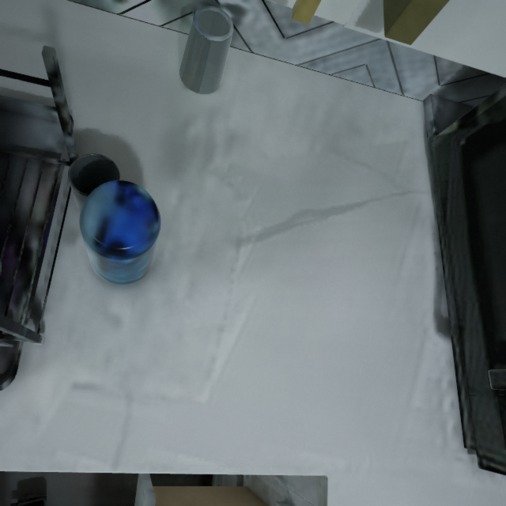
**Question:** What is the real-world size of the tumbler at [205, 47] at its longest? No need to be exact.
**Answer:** 12 centimetres.

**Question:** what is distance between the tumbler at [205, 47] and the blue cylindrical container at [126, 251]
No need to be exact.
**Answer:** 32 centimetres.

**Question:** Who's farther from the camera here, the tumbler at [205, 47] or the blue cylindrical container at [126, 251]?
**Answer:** The tumbler.

